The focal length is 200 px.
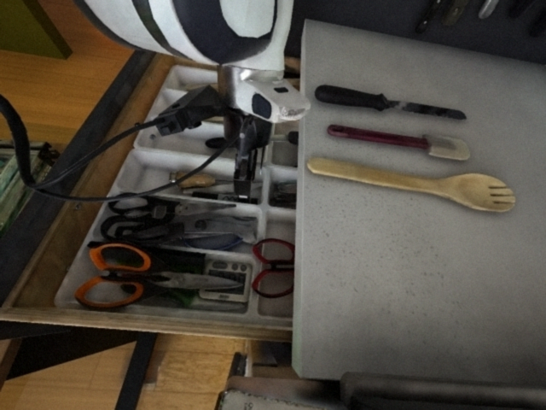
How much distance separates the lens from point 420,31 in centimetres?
46.6

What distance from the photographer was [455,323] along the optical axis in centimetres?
21.8

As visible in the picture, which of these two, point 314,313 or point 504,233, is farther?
point 504,233

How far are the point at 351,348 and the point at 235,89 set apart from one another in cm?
30.9

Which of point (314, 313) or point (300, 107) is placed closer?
point (314, 313)

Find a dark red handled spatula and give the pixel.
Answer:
(439, 150)

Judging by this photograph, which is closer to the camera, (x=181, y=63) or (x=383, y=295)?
(x=383, y=295)

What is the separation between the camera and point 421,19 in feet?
1.487

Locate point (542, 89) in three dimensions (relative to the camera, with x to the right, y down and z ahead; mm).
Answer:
(613, -263, 463)

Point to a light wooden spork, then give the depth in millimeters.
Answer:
(473, 193), 293 millimeters

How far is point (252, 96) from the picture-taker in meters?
0.240

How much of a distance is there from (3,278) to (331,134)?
0.458 m

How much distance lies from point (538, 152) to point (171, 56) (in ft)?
2.642

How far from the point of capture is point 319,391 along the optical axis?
18.5 centimetres

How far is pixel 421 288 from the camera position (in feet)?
0.758

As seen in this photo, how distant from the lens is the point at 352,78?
0.398 metres

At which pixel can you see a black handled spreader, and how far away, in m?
(377, 101), 0.347 m

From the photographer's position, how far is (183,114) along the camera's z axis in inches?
9.34

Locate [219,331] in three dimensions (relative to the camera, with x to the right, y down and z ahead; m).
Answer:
(-0.065, 0.155, 0.249)

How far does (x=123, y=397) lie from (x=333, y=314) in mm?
1048
